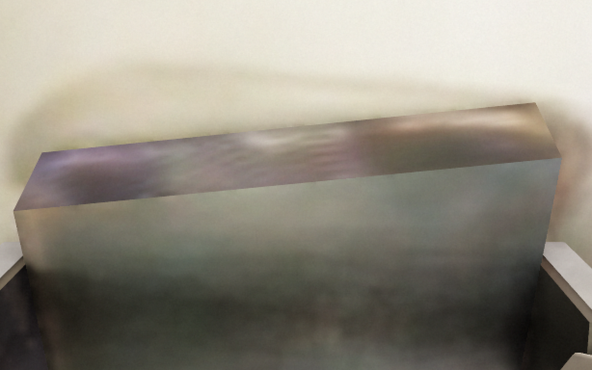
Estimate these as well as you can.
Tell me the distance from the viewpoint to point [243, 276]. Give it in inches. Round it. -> 5
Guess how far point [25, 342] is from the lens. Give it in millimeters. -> 125
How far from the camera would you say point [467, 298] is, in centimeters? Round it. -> 13
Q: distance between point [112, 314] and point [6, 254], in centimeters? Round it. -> 2
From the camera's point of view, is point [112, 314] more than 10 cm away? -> Yes
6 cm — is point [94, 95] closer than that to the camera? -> No
